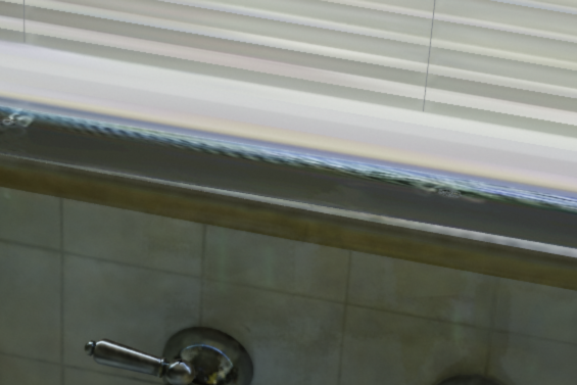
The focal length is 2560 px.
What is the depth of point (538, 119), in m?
1.760
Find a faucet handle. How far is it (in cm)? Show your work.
Pixel: (110, 350)
Edges: (84, 346), (193, 376)
Span in the image = sqrt((193 - 84)**2 + (376 - 346)**2) = 113 px
Real span ~ 8.4 cm
Depth = focal length * real span / span in the image = 2560 * 8.4 / 113 = 190.3 cm
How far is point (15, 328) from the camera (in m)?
1.971
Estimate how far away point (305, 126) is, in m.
1.803
